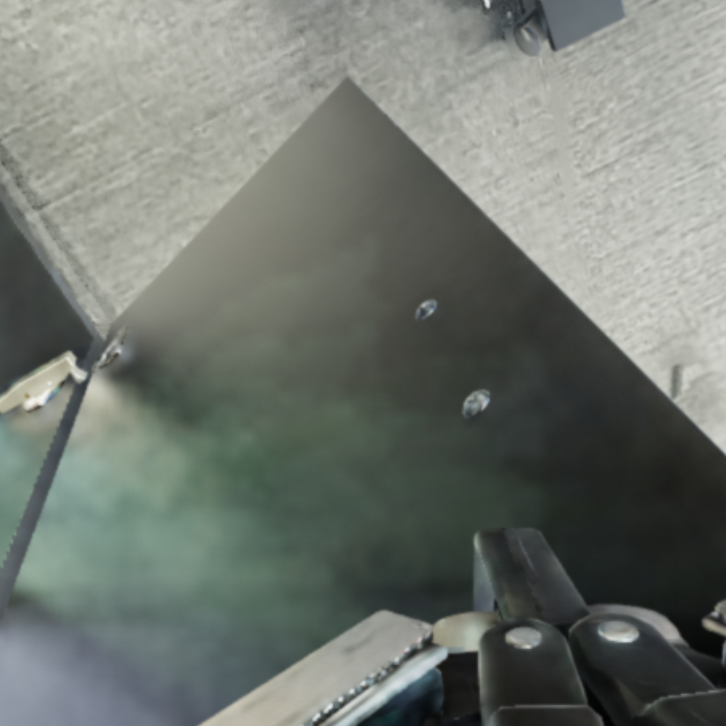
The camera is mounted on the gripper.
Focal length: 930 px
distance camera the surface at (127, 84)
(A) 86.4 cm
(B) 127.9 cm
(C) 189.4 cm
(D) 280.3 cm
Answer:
A
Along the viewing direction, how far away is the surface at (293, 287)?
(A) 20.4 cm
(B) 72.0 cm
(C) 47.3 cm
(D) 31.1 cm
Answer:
C
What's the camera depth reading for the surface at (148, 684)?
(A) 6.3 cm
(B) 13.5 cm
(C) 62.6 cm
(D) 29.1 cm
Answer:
D
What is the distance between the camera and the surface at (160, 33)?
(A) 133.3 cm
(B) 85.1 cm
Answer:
B
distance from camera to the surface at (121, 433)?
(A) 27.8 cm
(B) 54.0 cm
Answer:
B
